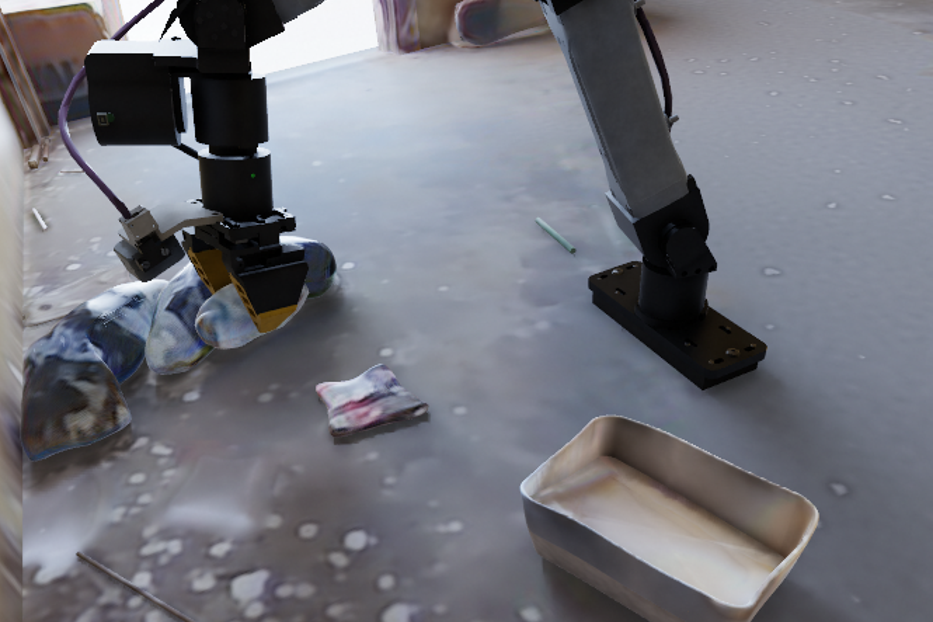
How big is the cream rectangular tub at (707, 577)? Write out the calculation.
Actual span ≈ 17.1 cm
Edges: (553, 455), (775, 588)
Apparent span = √((775 − 553)² + (588 − 455)²) = 259 px
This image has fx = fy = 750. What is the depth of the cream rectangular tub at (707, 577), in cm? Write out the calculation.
Depth = focal length × actual span / apparent span = 750 × 17.1 / 259 = 49.5 cm
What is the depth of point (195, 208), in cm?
59.8
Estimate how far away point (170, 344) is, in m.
0.795
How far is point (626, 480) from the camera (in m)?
0.587
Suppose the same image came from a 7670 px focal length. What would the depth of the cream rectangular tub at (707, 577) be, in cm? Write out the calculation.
Depth = focal length × actual span / apparent span = 7670 × 17.1 / 259 = 506.4 cm
